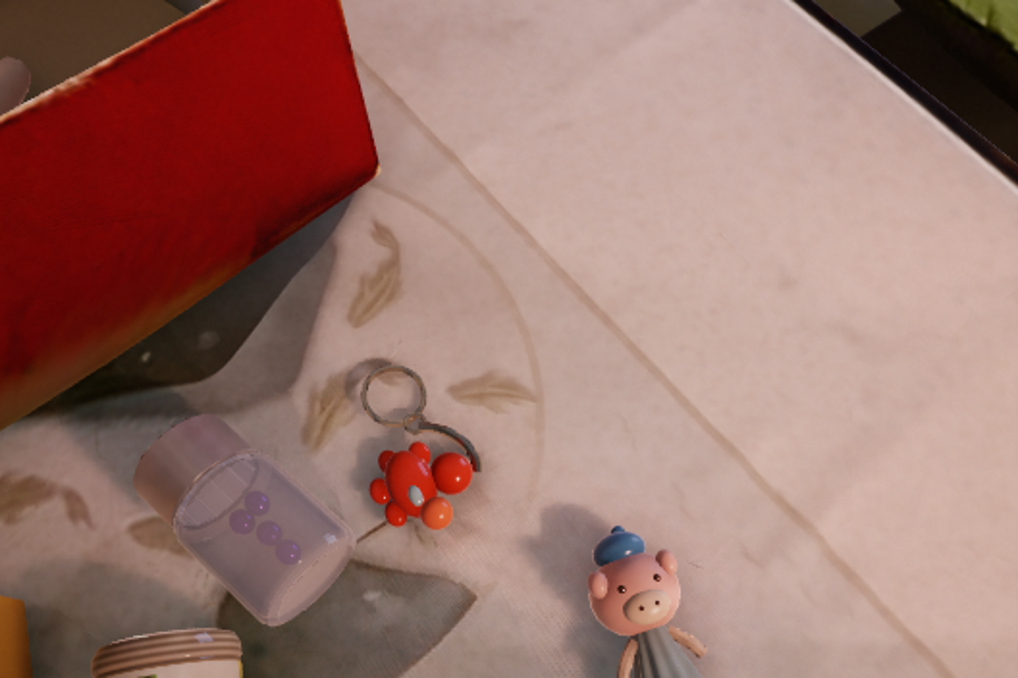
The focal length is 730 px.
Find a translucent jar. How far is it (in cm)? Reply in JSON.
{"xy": [234, 526], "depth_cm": 22.6}
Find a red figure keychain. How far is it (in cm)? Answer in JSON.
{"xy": [409, 492], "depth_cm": 25.6}
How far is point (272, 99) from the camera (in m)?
0.250
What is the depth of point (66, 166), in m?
0.218
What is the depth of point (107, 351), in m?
0.283
